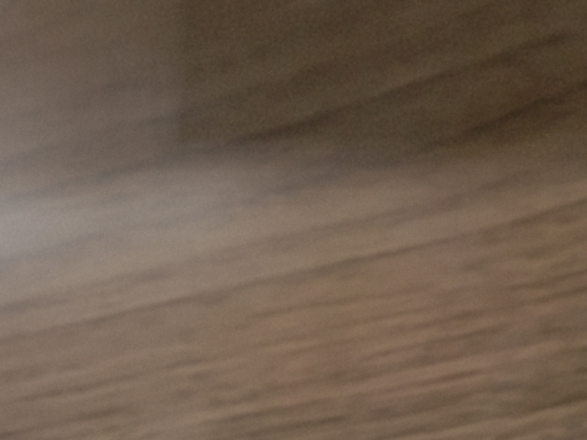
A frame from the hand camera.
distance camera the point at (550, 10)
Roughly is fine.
5 in
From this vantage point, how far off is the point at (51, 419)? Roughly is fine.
5 in
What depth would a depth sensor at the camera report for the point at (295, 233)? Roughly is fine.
5 in
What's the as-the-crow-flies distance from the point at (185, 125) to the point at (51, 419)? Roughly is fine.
2 in
